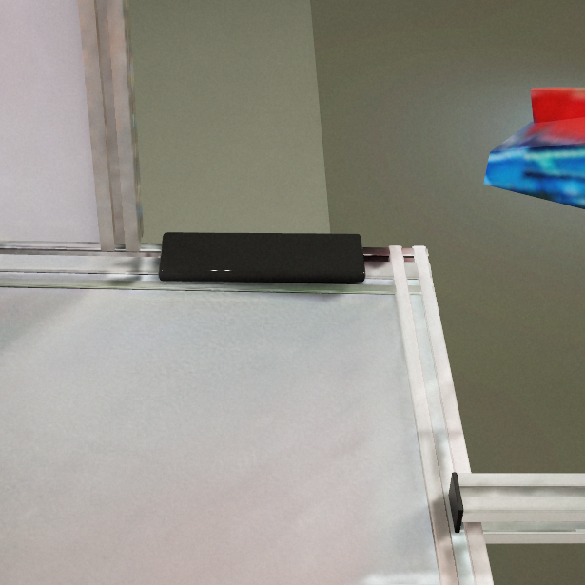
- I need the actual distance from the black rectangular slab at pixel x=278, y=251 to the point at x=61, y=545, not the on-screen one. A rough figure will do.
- About 30 cm apart.
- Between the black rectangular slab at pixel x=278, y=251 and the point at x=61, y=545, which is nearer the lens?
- That's the point at x=61, y=545.
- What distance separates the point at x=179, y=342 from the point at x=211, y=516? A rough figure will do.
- Somewhere around 16 cm.
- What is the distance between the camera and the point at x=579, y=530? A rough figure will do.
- Somewhere near 66 cm.
